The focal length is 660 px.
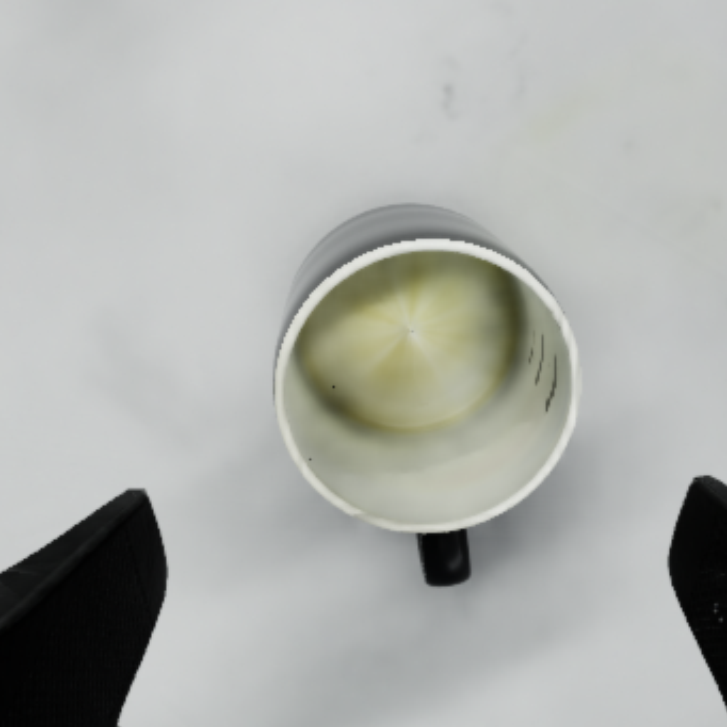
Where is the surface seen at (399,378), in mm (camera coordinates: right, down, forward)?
(14, 6, 253)

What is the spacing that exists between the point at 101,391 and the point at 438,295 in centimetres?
14.6

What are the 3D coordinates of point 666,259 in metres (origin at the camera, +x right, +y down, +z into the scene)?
(0.125, -0.045, 0.251)

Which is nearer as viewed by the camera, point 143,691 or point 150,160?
point 150,160

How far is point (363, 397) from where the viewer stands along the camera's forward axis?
25.6 centimetres

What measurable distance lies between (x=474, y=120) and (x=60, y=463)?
228 mm

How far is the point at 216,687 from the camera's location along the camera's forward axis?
1.017 ft

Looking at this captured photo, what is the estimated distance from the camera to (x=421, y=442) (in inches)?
9.94

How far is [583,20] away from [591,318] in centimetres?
12.3

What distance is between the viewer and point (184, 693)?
1.022 feet

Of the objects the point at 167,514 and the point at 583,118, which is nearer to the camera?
the point at 583,118

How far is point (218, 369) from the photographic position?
0.264 metres

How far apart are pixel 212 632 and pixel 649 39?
33.2cm

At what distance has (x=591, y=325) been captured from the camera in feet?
0.849

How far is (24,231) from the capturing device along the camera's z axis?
24.7cm

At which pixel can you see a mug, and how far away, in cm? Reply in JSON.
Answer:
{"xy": [455, 374], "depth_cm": 25.3}

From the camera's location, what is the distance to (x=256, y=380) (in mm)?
265

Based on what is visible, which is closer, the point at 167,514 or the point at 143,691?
the point at 167,514
